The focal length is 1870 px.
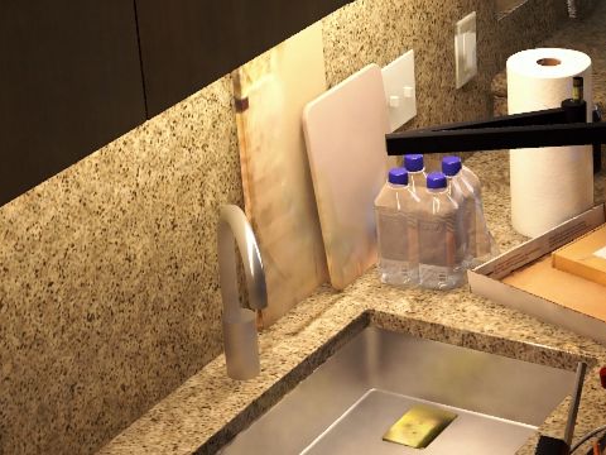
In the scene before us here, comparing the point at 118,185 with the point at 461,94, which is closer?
the point at 118,185

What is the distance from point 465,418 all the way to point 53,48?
116.7 centimetres

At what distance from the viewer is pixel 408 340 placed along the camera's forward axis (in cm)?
279.8

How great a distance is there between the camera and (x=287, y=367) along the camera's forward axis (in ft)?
8.733

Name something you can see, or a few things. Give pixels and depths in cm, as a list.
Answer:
- sponge [436, 420]: 276.7 cm

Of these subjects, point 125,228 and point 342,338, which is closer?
point 125,228

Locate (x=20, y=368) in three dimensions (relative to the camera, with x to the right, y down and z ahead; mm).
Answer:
(-348, 174, 2317)

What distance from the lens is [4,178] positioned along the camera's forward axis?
1778 millimetres

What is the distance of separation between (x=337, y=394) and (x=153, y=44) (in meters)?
0.965

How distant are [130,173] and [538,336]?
0.656m

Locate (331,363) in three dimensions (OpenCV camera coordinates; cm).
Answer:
(4.2, 19.9, 274.9)

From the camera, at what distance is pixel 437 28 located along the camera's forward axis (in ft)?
10.244

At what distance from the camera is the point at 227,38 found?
81.27 inches

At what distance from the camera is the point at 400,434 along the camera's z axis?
2.736 m

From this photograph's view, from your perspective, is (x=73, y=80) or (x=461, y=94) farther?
(x=461, y=94)

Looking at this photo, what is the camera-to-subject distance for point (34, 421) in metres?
2.359

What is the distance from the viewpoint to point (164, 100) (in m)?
1.981

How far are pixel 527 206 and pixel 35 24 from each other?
134.9 cm
